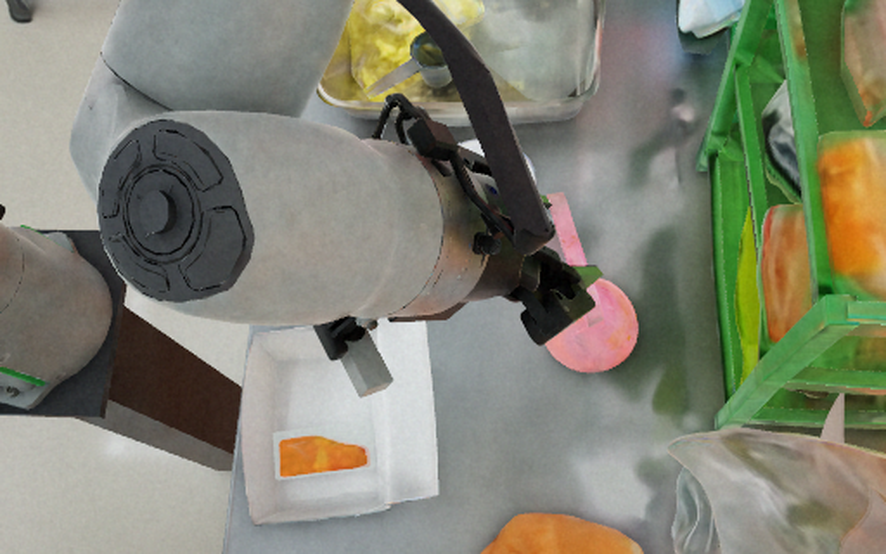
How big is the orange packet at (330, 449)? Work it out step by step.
True size ≈ 9.8 cm
Edges: (273, 456), (373, 444)
Apparent size = √((373 - 273)² + (456 - 444)²) = 101 px
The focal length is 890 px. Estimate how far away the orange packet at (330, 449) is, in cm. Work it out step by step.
Distance = focal length · true size / apparent size = 890 · 9.8 / 101 = 86.4 cm
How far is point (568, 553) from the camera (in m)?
0.768
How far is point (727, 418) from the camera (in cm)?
77.1
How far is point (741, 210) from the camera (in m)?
0.887
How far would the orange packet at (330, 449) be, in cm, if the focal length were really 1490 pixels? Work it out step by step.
Distance = focal length · true size / apparent size = 1490 · 9.8 / 101 = 144.6 cm
